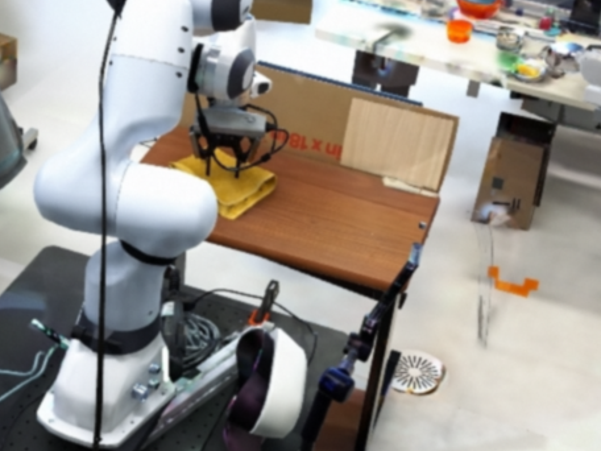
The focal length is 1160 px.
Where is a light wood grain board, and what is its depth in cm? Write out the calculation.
Position in the image: (396, 153)
Opposite edges: (345, 132), (445, 156)
Apparent size = sqrt((445 - 345)^2 + (156 - 132)^2) = 103 px
Actual size ≈ 21.4 cm
Depth = focal length * actual size / apparent size = 1160 * 21.4 / 103 = 241.0 cm
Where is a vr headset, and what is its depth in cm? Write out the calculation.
Position in the image: (265, 416)
Opposite edges: (238, 389), (302, 399)
Apparent size = sqrt((302 - 238)^2 + (399 - 389)^2) = 65 px
Actual size ≈ 9.9 cm
Depth = focal length * actual size / apparent size = 1160 * 9.9 / 65 = 176.7 cm
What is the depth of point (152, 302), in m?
1.69
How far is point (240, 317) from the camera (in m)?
2.05
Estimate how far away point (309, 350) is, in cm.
202.4
